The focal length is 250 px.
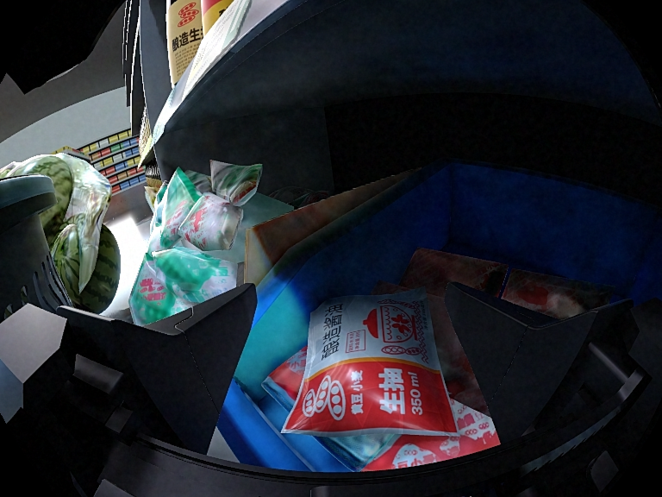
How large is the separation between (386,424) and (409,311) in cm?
9.6

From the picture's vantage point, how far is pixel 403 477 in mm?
32

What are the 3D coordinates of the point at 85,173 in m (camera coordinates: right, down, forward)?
(-0.617, -0.188, 0.408)

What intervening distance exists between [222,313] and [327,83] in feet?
1.019

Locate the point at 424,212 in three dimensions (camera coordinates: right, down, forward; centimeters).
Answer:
(13.0, -5.0, 33.5)

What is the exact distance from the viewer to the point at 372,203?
0.918 feet

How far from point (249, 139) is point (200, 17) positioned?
0.347m

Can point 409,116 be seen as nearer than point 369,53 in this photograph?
No

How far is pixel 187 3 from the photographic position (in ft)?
0.579

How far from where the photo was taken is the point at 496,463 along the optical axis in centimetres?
2.2

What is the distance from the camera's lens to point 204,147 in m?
0.471

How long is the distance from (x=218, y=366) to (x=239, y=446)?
0.315 ft

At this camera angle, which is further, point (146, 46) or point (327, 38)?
point (146, 46)

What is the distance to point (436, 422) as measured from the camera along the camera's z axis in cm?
11.9

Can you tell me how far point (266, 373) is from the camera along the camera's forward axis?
0.207 metres

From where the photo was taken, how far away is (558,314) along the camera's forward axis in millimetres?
174

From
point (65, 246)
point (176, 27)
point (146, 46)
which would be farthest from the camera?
point (65, 246)

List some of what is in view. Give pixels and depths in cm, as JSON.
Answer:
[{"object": "bagged watermelon", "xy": [98, 187], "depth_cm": 40.9}]
